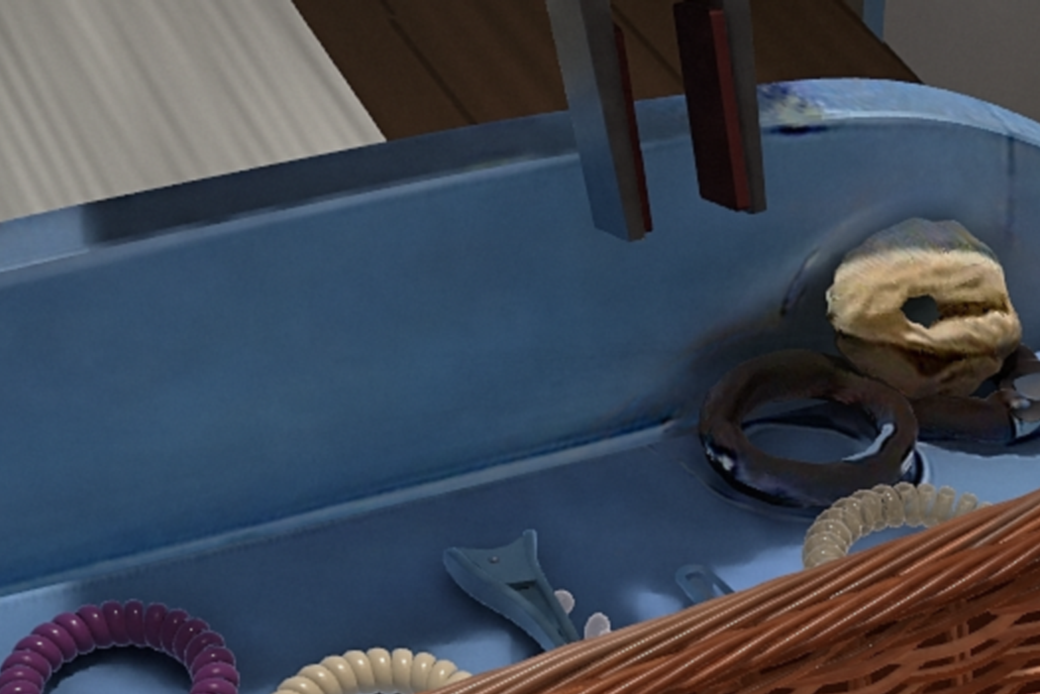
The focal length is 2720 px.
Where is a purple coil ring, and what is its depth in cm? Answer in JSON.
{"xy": [119, 627], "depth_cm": 60.7}
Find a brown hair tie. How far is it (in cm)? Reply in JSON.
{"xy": [769, 375], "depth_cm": 67.9}
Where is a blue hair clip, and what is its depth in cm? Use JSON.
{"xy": [525, 585], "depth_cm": 62.0}
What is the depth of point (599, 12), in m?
0.552
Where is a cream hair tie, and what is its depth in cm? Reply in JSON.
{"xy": [908, 351], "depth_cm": 66.9}
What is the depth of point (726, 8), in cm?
56.2
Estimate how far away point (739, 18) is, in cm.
56.3
